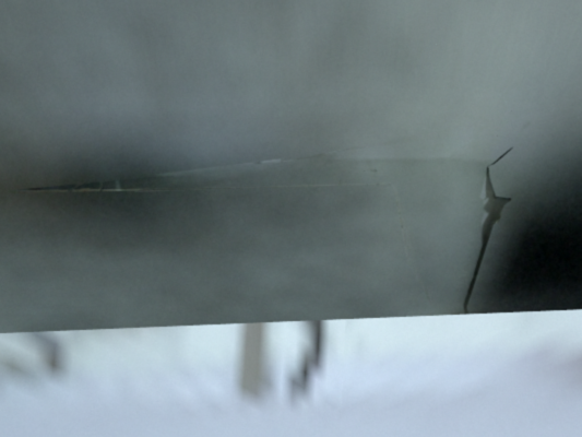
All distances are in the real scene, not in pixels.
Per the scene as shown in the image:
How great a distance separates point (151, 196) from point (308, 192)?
0.479 meters

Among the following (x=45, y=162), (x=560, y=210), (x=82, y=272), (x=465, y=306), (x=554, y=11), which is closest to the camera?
(x=554, y=11)

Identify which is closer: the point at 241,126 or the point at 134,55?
the point at 134,55

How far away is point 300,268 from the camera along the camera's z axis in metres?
1.586

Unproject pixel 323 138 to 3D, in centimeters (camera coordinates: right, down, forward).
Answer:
(9.2, -22.4, 125.1)

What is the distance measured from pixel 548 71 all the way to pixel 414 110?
0.345 meters

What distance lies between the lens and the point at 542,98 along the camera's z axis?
117.6 centimetres

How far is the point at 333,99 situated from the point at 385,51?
0.176 metres

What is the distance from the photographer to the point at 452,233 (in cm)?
148.4

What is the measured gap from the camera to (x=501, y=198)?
4.562 feet

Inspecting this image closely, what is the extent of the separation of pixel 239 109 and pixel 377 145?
39.6 cm

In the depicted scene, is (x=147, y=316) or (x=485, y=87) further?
(x=147, y=316)

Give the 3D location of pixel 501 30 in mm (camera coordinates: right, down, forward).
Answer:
(506, -452, 1063)

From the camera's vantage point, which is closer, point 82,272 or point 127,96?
point 127,96

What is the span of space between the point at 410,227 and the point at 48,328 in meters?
1.441

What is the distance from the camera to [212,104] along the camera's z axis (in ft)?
3.887

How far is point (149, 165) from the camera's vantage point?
4.286 ft

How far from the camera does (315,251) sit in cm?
153.5

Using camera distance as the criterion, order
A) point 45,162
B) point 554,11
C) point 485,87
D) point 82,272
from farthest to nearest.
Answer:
point 82,272, point 45,162, point 485,87, point 554,11

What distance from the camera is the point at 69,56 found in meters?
1.103

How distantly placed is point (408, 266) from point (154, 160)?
3.027ft

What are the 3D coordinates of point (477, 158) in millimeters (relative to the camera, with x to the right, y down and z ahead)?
(546, -174, 1297)

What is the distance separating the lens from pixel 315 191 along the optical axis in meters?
1.370
